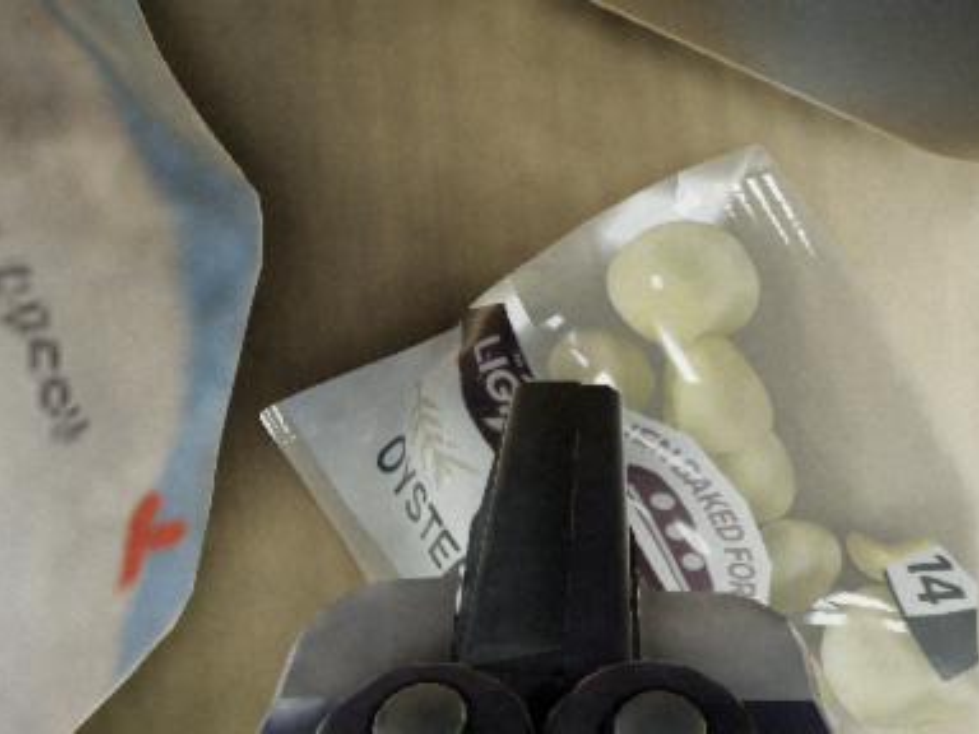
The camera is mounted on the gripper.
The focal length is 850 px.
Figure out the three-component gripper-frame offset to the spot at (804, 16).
right 25 mm, up 42 mm, forward 22 mm
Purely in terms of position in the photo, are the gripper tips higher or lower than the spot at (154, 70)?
lower
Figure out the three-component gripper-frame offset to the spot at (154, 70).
left 62 mm, up 31 mm, forward 56 mm
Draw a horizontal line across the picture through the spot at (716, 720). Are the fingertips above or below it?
above
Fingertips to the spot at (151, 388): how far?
62 mm
